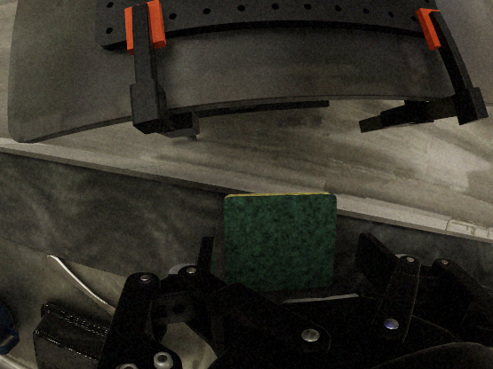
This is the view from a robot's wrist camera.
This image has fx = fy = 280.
Gripper frame: the utensil at (x=53, y=263)'s up/down offset from the tool axis?
a: up by 4.5 inches b: down by 4.5 inches
-> b
Gripper frame: the spot at pixel (x=247, y=255)'s up/down offset from the tool axis (inches)?
-> Down by 0.6 inches.
Gripper frame: the spot at pixel (x=72, y=172)'s up/down offset from the tool axis?
a: up by 1.5 inches b: down by 1.5 inches
-> a
How far forward until the jaws are level with the spot at pixel (x=72, y=172)?
a: 0.8 inches b: 1.4 inches
-> b
